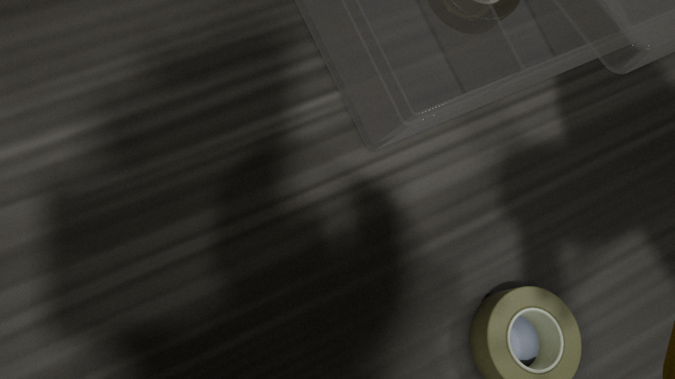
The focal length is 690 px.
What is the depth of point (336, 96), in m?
0.370
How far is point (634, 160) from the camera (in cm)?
41.5
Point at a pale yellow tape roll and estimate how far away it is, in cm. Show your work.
Location: (531, 358)
Edges: (469, 340), (581, 340)
Apparent size = 581 - 469 = 112 px
Real size ≈ 5.8 cm
Depth = focal length × real size / apparent size = 690 × 5.8 / 112 = 35.7 cm
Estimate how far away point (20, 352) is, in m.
0.301
